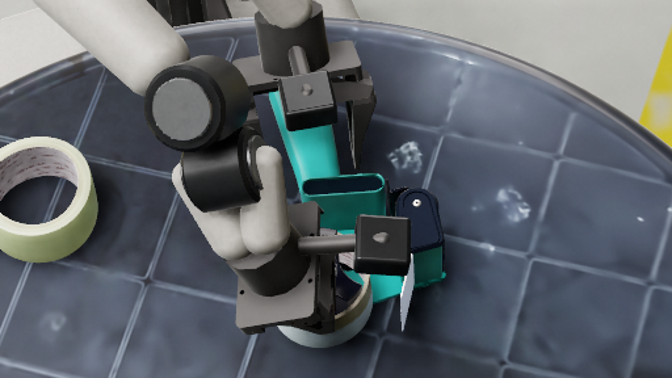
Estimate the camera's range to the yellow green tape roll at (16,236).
1.93 m
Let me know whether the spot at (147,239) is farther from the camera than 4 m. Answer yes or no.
no
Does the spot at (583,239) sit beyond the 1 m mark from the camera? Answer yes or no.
yes
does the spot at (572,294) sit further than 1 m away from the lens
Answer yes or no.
yes
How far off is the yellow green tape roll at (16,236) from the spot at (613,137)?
0.52 m
